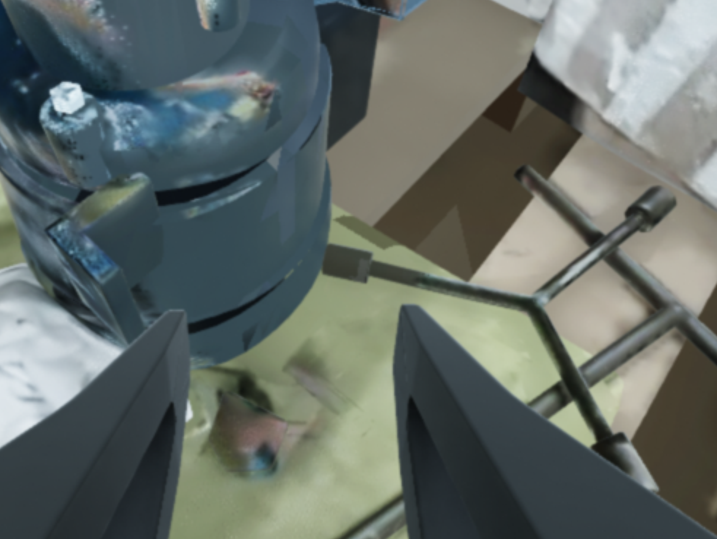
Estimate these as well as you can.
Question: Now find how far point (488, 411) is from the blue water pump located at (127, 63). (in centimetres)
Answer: Somewhere around 15.8 cm.

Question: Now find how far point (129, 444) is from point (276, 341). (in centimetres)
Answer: Somewhere around 24.2 cm.

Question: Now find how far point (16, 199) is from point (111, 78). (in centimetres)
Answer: Somewhere around 6.9 cm.

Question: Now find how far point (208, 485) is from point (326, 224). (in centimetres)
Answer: Somewhere around 12.2 cm.

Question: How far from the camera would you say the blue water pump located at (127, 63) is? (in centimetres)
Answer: Close to 18.9 cm.

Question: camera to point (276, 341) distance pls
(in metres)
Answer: About 0.319 m from the camera.

